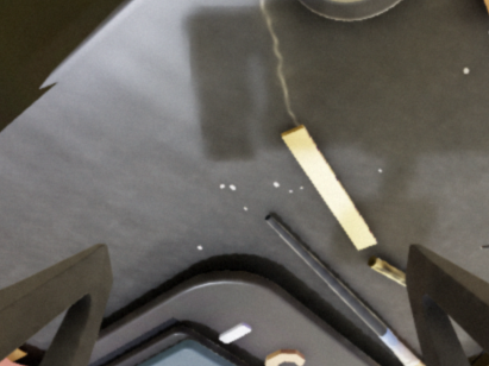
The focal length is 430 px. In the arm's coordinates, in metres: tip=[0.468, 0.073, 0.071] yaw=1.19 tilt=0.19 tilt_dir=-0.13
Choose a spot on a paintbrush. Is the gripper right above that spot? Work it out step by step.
Paintbrush: at (407, 359)
Where the gripper would land: (256, 126)
Gap right in the picture ≈ 0.098 m
Gap up in the picture ≈ -0.186 m
Picture right, in the arm's axes = (cos(yaw), sin(yaw)) = (cos(1.19), sin(1.19)) = (0.372, 0.928)
Picture up, in the arm's axes = (-sin(yaw), cos(yaw)) = (-0.928, 0.372)
Move = gap right * picture right + gap up * picture up = 0.098 * (0.372, 0.928) + (-0.186) * (-0.928, 0.372) = (0.209, 0.022) m
New position = tip + move = (0.468, 0.073) + (0.209, 0.022) = (0.677, 0.095) m
Length of the move = sqrt(0.209^2 + 0.022^2) = 0.210 m
Lined up (within 0.02 m)? 0.210 >= 0.02, so no
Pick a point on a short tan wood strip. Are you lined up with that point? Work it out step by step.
Short tan wood strip: at (331, 185)
Where the gripper would land: (256, 126)
Gap right in the picture ≈ 0.036 m
Gap up in the picture ≈ -0.033 m
Picture right, in the arm's axes = (cos(yaw), sin(yaw)) = (cos(1.19), sin(1.19)) = (0.372, 0.928)
Picture up, in the arm's axes = (-sin(yaw), cos(yaw)) = (-0.928, 0.372)
Move = gap right * picture right + gap up * picture up = 0.036 * (0.372, 0.928) + (-0.033) * (-0.928, 0.372) = (0.044, 0.021) m
New position = tip + move = (0.468, 0.073) + (0.044, 0.021) = (0.512, 0.094) m
Length of the move = sqrt(0.044^2 + 0.021^2) = 0.049 m
Lined up (within 0.02 m)? 0.049 >= 0.02, so no
